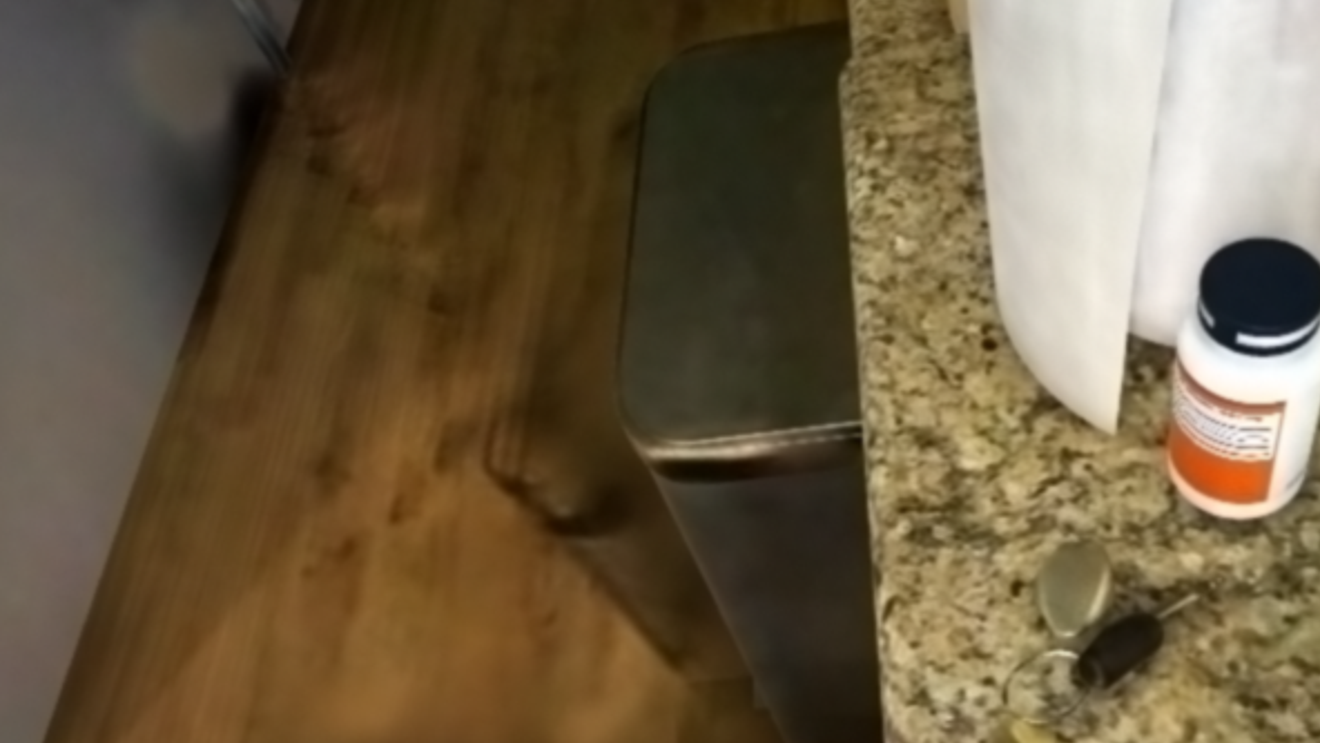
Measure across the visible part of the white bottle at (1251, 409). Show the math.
Real size ≈ 4.8 cm
Endpoints: (1173, 400), (1317, 418)
Apparent size = √((1317 − 1173)² + (418 − 400)²) = 145 px
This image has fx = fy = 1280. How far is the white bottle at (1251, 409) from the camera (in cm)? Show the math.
Depth = focal length × real size ÷ apparent size = 1280 × 4.8 ÷ 145 = 42.4 cm
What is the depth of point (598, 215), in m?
2.06
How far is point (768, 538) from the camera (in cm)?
100.1
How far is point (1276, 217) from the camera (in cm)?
45.7
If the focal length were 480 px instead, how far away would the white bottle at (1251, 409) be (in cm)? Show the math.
Depth = focal length × real size ÷ apparent size = 480 × 4.8 ÷ 145 = 15.9 cm
